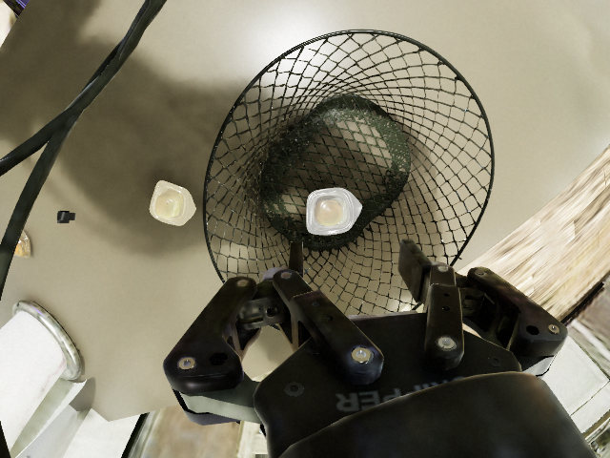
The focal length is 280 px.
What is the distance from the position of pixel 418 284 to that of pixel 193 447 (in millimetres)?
768

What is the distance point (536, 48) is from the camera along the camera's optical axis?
0.652 feet

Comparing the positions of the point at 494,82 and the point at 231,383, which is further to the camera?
the point at 494,82

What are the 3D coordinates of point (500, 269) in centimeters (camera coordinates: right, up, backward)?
(111.8, -23.1, -133.4)

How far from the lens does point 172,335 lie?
1.069ft

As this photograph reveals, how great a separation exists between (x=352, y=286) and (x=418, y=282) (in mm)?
169

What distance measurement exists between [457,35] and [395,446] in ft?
1.029

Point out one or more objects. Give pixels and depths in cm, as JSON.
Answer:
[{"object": "black mesh bin", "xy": [330, 114], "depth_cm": 23.3}, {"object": "small plastic container", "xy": [340, 217], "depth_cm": 23.6}, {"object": "silver paper towel holder", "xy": [27, 306], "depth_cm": 29.7}]

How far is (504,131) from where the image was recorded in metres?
0.237

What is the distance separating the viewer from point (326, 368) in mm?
73

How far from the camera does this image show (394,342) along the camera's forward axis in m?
0.082

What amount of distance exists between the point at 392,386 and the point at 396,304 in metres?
0.260

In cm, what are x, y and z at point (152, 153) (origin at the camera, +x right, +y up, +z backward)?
(-15.3, 7.6, -24.7)

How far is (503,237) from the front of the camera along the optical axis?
27.9cm

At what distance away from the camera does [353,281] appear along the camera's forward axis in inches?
11.62

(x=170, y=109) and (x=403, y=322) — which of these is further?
(x=170, y=109)

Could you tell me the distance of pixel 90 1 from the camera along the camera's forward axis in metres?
0.179
